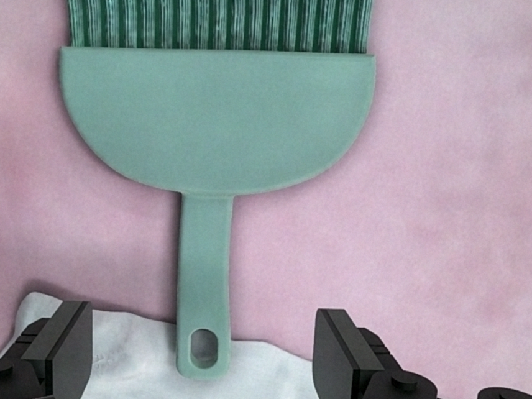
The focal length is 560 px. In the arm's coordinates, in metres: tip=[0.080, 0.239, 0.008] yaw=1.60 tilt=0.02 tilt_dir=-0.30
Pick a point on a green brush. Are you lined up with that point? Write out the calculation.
Green brush: pixel (234, 37)
Where the gripper would land: (206, 259)
Gap right in the image ≈ 0.008 m
Gap up in the image ≈ 0.086 m
Image right, in the arm's axes = (cos(yaw), sin(yaw)) = (cos(1.60), sin(1.60)) = (-0.029, 1.000)
Image up, in the arm's axes = (-sin(yaw), cos(yaw)) = (-1.000, -0.029)
Move = gap right × image right + gap up × image up = 0.008 × (-0.029, 1.000) + 0.086 × (-1.000, -0.029) = (-0.086, 0.006) m
New position = tip + move = (0.080, 0.239) + (-0.086, 0.006) = (-0.006, 0.245) m
Length of the move = √((-0.086)² + 0.006²) = 0.086 m
Lined up (within 0.02 m)? 0.086 ≥ 0.02, so no
